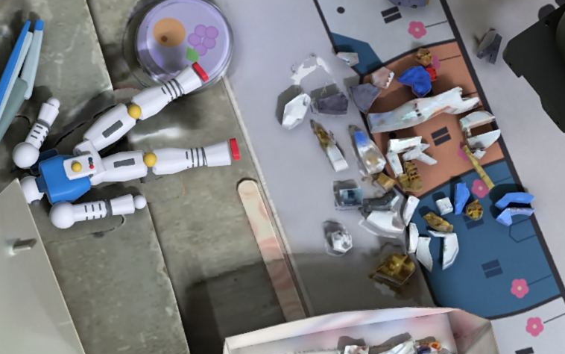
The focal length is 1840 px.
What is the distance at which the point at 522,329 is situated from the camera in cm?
122.4

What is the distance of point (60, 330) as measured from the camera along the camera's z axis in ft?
3.530

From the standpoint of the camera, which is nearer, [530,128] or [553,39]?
[553,39]

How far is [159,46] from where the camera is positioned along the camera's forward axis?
49.75 inches

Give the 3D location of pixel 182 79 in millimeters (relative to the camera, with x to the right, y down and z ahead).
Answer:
(-66, -65, 1223)

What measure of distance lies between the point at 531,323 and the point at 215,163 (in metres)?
0.236

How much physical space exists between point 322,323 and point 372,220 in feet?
0.271

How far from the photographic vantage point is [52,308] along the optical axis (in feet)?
3.541

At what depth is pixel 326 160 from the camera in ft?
4.117

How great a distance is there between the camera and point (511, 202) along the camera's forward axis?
1.250 meters

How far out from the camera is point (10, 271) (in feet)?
3.557

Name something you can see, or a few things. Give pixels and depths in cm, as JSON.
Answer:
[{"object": "wooden stick", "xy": [267, 252], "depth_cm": 123.4}]

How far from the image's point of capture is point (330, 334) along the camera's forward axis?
1.216 meters

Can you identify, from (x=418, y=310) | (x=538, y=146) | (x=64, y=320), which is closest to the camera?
(x=64, y=320)

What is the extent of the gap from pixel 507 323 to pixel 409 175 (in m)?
0.119

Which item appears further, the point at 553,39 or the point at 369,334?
the point at 369,334

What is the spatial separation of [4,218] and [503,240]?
0.350 meters

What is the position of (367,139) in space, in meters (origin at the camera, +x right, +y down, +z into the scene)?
(0.058, -0.026, 1.251)
